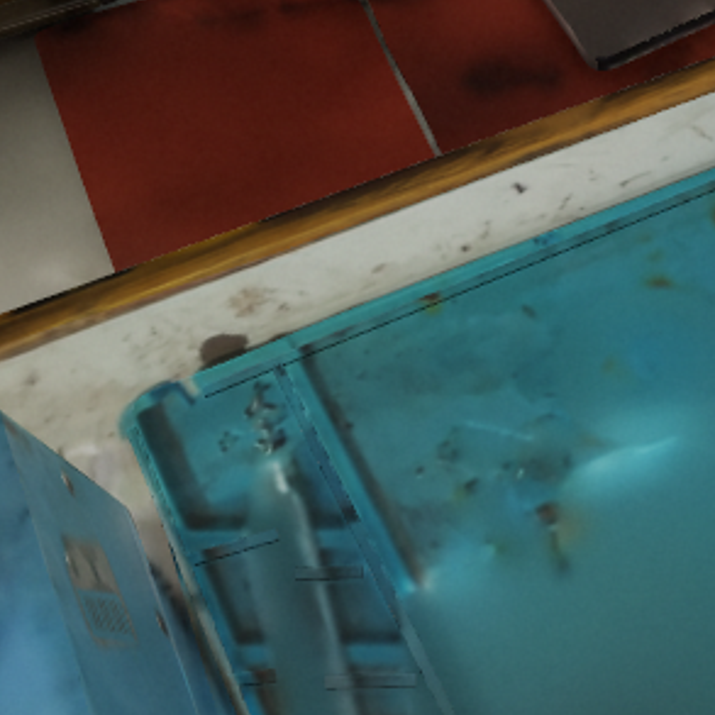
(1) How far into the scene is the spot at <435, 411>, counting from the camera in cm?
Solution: ~36.9 cm
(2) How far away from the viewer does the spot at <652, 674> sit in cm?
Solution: ~32.7 cm
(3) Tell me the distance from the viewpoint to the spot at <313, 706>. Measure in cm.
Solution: ~33.7 cm
